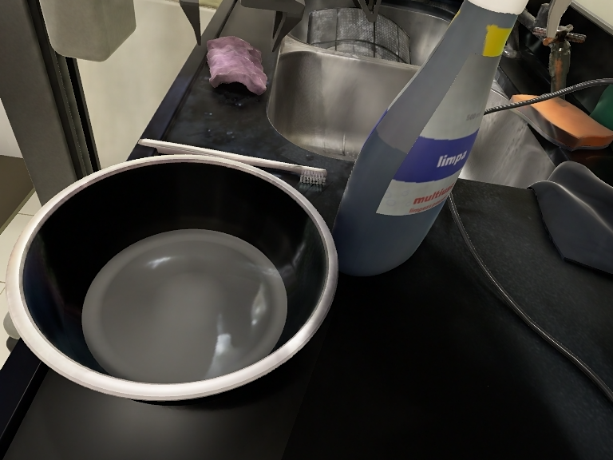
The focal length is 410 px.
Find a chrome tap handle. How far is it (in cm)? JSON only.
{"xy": [558, 39], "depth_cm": 57.4}
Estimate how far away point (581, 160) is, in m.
0.53
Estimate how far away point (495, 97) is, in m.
0.71
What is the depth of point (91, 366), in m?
0.23
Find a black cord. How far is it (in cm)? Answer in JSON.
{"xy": [522, 315], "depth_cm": 32.1}
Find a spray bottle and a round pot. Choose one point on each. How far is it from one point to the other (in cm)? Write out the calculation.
Spray bottle: pixel (387, 212), depth ≈ 27.4 cm
Round pot: pixel (164, 232), depth ≈ 31.1 cm
Difference in the image plane ≈ 16.3 cm
Depth difference = 31.1 − 27.4 = 3.7 cm
Total distance = √(difference in the image plane² + depth difference²) = √(16.3² + 3.7²) = 16.7 cm
